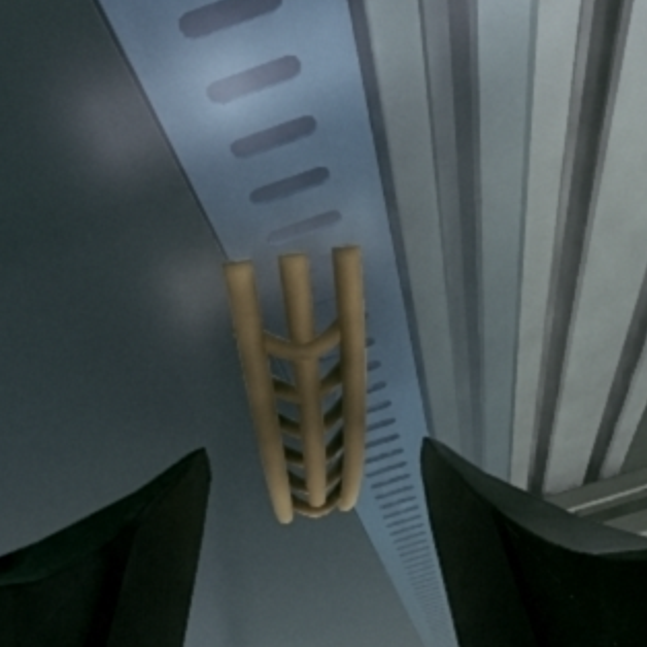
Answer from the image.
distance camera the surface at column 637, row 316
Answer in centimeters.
That's 17.4 centimeters.
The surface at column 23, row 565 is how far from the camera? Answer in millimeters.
That's 70 millimeters.
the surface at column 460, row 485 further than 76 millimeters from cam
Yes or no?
yes
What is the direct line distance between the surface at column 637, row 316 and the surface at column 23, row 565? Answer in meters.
It comes to 0.190 meters.
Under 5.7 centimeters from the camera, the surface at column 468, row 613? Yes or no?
no
